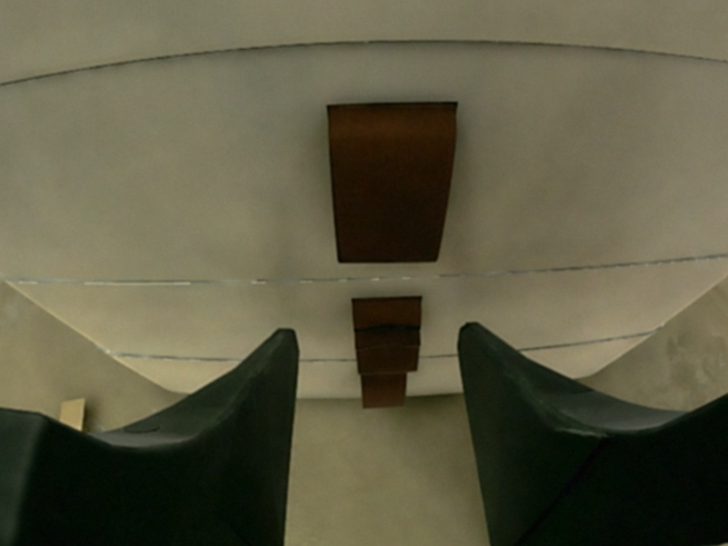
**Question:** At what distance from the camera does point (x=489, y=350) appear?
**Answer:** 117 millimetres

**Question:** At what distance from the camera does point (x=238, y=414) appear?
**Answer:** 91 millimetres

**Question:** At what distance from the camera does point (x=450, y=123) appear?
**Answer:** 76 millimetres

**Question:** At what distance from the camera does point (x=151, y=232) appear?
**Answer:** 110 millimetres

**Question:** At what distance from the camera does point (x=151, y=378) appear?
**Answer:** 244 millimetres

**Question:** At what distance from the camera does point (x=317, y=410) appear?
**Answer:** 270 millimetres

